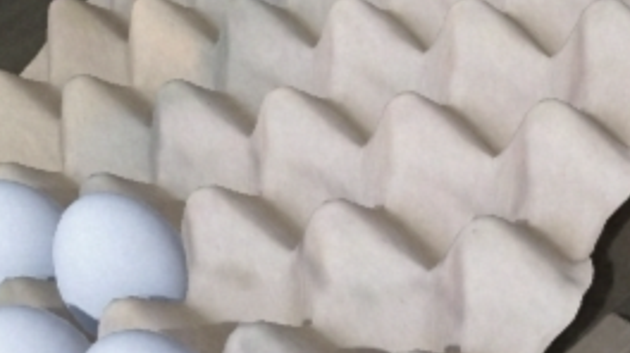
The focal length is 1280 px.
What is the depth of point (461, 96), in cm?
41.7
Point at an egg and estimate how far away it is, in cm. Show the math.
Position in the image: (89, 244)
Opposite edges: (57, 280), (176, 231)
Size in pixels = √((176 - 57)² + (280 - 231)²) = 129 px
Actual size ≈ 3.9 cm
Distance = focal length × actual size / size in pixels = 1280 × 3.9 / 129 = 38.7 cm
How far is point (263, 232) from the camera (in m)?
0.394
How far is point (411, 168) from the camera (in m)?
0.390
